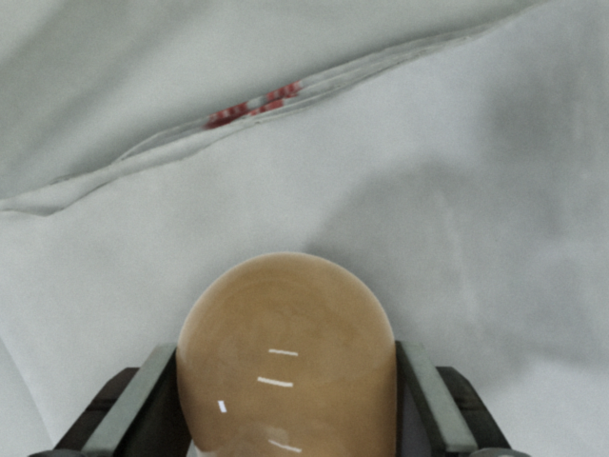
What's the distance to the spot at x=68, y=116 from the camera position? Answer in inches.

Approximately 5.2 inches

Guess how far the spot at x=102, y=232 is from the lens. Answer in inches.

Approximately 4.4 inches

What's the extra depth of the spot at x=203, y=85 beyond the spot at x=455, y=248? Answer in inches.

Approximately 1.0 inches

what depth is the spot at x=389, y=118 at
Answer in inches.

Approximately 4.0 inches

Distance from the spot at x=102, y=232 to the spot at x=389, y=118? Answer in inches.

Approximately 2.8 inches

